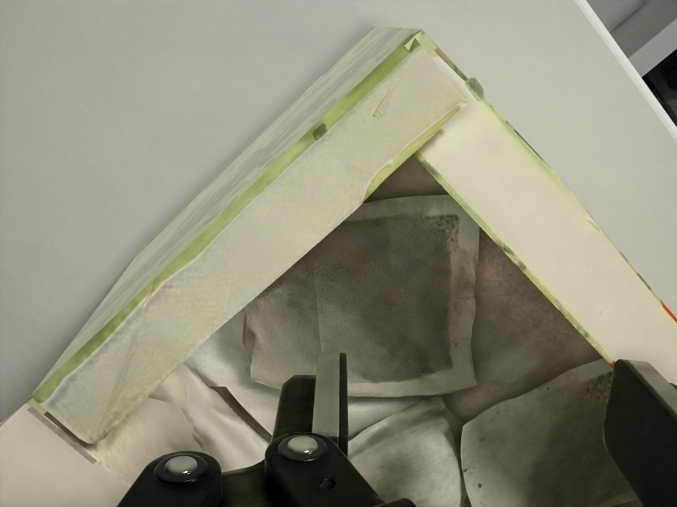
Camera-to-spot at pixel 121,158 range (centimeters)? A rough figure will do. 28 cm.
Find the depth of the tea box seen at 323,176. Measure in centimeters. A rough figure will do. 16 cm.
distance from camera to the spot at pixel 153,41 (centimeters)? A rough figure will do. 27 cm.
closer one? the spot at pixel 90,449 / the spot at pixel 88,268 The spot at pixel 90,449.
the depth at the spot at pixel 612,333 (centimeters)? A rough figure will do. 17 cm.
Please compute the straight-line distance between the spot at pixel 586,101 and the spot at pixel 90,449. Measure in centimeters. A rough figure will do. 22 cm.
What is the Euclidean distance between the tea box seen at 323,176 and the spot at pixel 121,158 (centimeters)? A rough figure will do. 15 cm.
